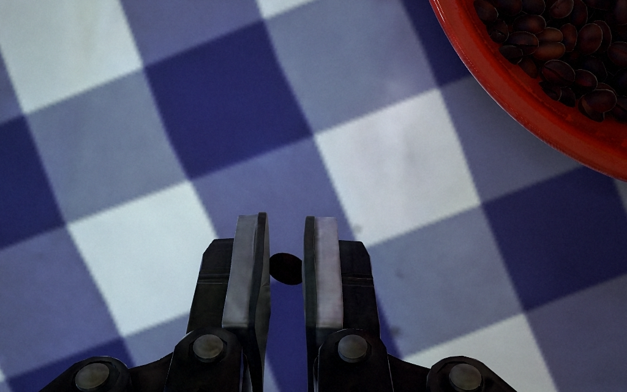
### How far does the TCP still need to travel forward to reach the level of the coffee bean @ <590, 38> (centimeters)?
~6.5 cm

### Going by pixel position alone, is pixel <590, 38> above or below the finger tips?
above

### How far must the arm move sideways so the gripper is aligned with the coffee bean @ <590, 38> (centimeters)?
right 8.7 cm

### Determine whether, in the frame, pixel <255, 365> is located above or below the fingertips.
below

